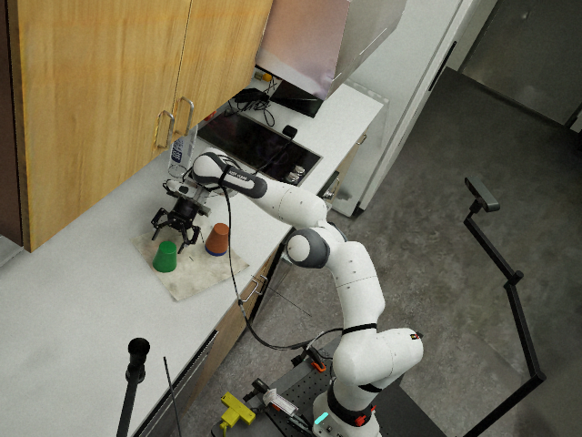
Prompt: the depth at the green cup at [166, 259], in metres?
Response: 1.69 metres.

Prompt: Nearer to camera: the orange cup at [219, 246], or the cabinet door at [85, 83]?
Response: The cabinet door.

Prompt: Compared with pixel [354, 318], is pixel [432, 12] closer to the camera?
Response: No.

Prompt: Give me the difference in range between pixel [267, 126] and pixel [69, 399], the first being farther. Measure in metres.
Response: 1.07 metres.

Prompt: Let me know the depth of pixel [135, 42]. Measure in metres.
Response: 1.01 metres.

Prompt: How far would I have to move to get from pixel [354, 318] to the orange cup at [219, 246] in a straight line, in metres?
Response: 0.61 metres.

